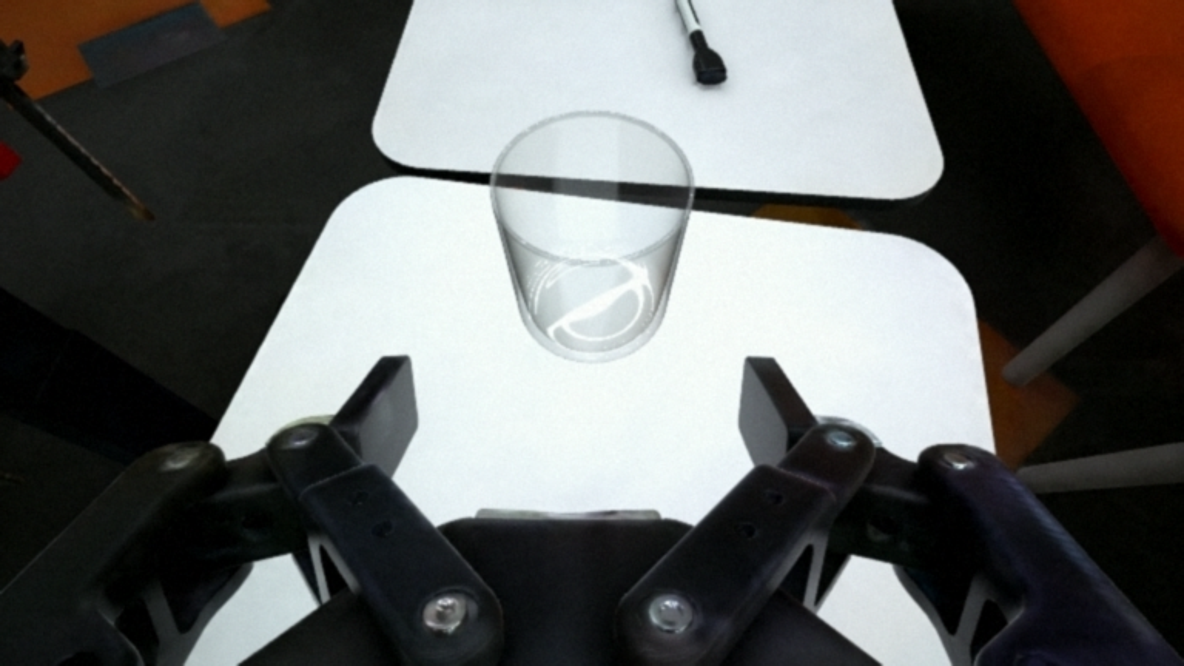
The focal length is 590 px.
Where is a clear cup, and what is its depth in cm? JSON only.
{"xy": [560, 202], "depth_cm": 29.4}
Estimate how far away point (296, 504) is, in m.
0.094
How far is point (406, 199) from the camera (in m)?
0.347
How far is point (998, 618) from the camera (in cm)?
8.7
